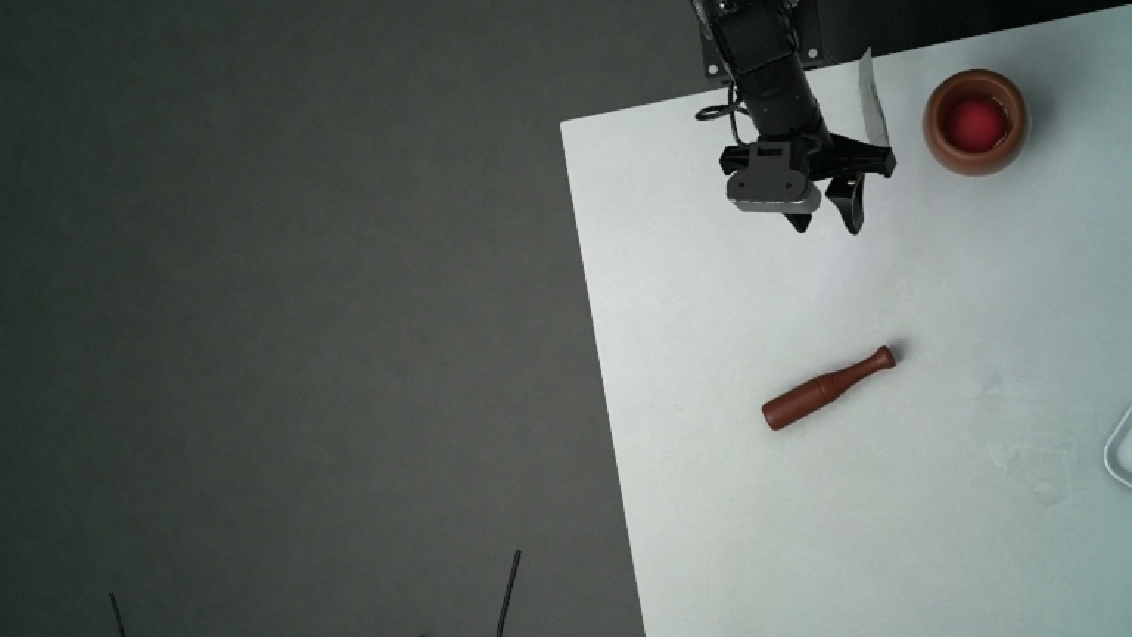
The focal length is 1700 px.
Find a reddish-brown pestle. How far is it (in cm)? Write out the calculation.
Position in the image: (802, 403)
Opposite edges: (765, 419), (893, 355)
Span in the image = sqrt((893 - 765)**2 + (419 - 355)**2) = 143 px
Physical span ~ 14.5 cm
Distance = focal length * physical span / span in the image = 1700 * 14.5 / 143 = 172.4 cm
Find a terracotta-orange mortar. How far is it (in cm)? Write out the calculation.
Position in the image: (1017, 137)
Opposite edges: (921, 123), (1031, 123)
Span in the image = 1031 - 921 = 110 px
Physical span ~ 10.3 cm
Distance = focal length * physical span / span in the image = 1700 * 10.3 / 110 = 159.2 cm
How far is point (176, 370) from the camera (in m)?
2.73
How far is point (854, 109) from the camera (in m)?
1.76
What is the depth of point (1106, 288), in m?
1.69
